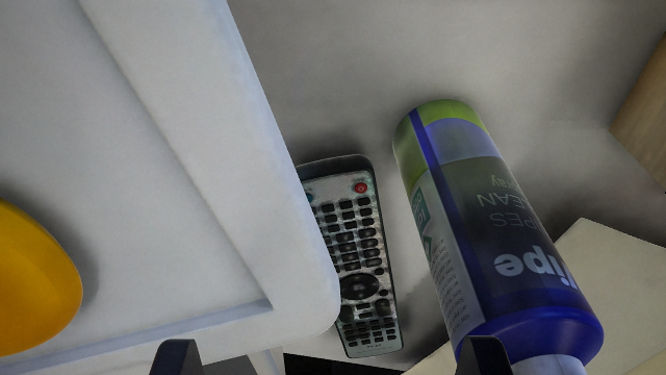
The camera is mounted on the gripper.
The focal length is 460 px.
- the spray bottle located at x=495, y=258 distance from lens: 0.16 m
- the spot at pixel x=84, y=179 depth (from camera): 0.12 m
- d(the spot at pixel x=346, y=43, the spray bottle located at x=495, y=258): 0.12 m
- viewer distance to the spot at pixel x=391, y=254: 0.33 m
